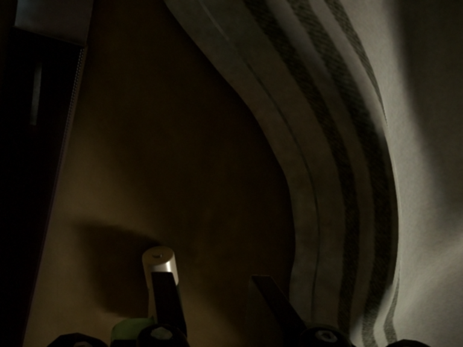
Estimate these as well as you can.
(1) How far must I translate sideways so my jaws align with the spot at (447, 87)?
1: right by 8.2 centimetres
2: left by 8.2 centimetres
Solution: 1
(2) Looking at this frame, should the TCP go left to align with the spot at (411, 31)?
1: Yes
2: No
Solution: 2
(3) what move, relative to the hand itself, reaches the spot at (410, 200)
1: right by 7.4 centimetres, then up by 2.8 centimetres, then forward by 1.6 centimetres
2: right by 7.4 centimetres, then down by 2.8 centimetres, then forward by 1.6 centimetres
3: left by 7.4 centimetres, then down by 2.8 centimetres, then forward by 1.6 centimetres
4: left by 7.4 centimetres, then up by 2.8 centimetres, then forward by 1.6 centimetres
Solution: 1
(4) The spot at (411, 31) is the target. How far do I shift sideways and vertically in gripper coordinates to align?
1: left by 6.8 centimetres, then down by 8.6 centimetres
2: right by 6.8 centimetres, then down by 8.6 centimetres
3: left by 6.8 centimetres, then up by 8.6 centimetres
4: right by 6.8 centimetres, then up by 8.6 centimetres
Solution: 4
